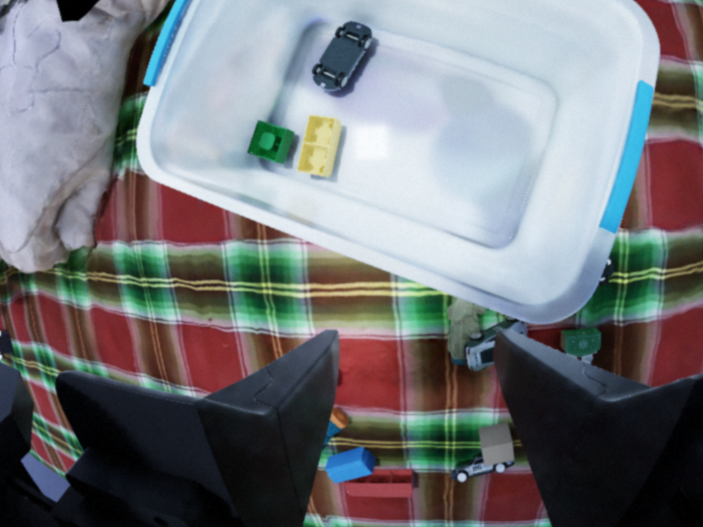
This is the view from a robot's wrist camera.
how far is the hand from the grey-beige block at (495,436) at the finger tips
Estimated at 22.2 cm.

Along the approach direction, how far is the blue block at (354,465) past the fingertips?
The blue block at (354,465) is 13.5 cm ahead.

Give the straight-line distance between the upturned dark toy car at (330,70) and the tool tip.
22.6 cm.

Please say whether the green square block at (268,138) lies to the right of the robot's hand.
No.

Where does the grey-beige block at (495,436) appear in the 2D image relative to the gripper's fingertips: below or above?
The grey-beige block at (495,436) appears below the gripper's fingertips in the 2D image.

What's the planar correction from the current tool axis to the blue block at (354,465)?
The sideways and vertical offset from the gripper's axis to the blue block at (354,465) is 4.2 cm left and 21.0 cm down.

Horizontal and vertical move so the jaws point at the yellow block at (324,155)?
The offset is 5.7 cm left and 6.0 cm up.

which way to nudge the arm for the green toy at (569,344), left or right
For the green toy at (569,344), it's right.

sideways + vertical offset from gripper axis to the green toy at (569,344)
The in-plane displacement from the gripper axis to the green toy at (569,344) amounts to 13.6 cm right and 8.1 cm down.

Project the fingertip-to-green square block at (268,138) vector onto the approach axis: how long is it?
17.5 cm.

